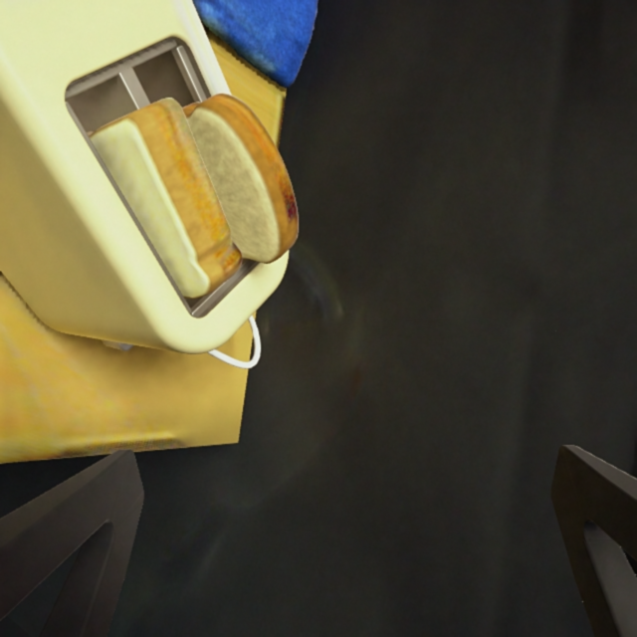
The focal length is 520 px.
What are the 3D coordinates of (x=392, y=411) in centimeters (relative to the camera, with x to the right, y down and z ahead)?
(6.1, 7.7, 42.7)

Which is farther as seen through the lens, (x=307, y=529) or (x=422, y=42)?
(x=307, y=529)

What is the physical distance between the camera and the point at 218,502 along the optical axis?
2.070ft

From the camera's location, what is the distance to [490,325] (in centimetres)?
35.9

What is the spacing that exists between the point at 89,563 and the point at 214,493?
1.879 ft

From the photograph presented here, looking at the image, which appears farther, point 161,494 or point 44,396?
point 161,494

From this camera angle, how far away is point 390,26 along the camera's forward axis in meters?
0.517

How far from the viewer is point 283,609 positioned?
1.681 ft

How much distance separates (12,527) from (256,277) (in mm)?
283

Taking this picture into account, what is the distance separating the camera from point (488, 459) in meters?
0.343

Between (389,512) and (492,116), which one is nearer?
(492,116)

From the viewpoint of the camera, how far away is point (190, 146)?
262mm

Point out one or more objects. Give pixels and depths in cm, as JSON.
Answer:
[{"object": "toaster cable", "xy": [219, 353], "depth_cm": 40.3}, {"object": "bread slice", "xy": [182, 227], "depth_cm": 26.6}]

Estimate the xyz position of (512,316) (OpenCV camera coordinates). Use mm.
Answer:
(129, -2, 345)

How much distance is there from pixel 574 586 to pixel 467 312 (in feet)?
0.594

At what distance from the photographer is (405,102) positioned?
47.1cm

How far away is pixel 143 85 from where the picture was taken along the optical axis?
336mm

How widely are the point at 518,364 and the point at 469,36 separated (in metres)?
0.269
